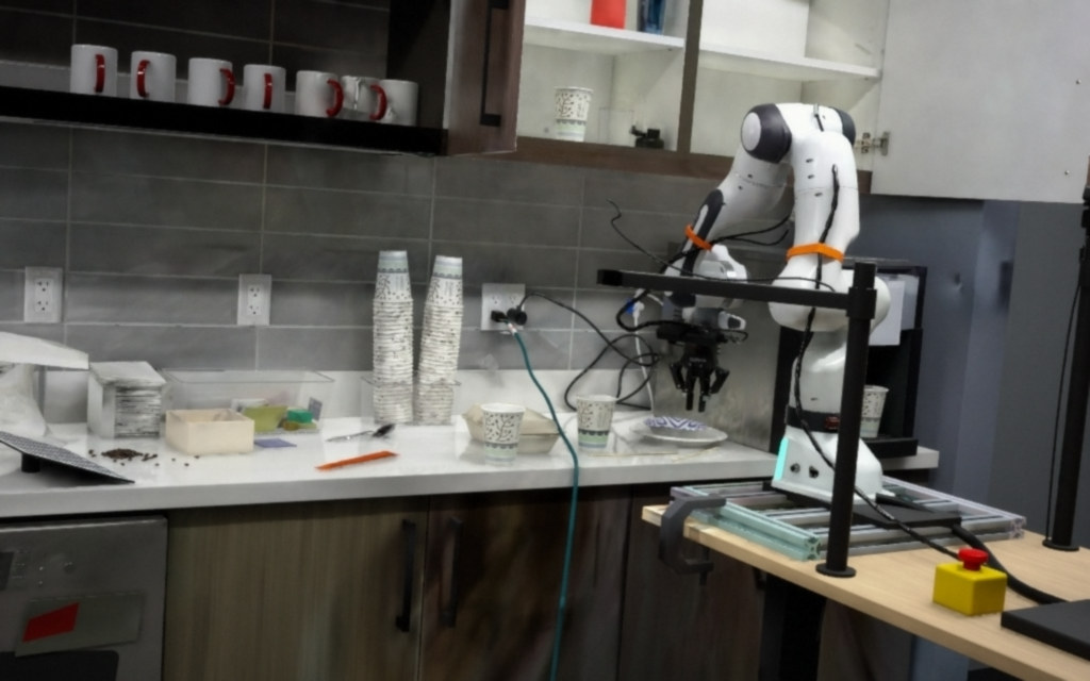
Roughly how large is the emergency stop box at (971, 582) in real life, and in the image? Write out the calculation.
Actual span ≈ 9.3 cm
Edge pixels: (934, 579), (1005, 586)
Span in the image = √((1005 - 934)² + (586 - 579)²) = 71 px
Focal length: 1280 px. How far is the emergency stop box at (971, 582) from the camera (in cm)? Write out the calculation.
Depth = focal length · actual span / span in the image = 1280 · 9.3 / 71 = 167.7 cm
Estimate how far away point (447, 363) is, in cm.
291.6
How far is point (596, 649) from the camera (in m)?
2.670
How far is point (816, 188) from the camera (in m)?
2.243
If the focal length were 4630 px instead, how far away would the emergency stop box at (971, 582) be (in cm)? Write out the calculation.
Depth = focal length · actual span / span in the image = 4630 · 9.3 / 71 = 606.5 cm
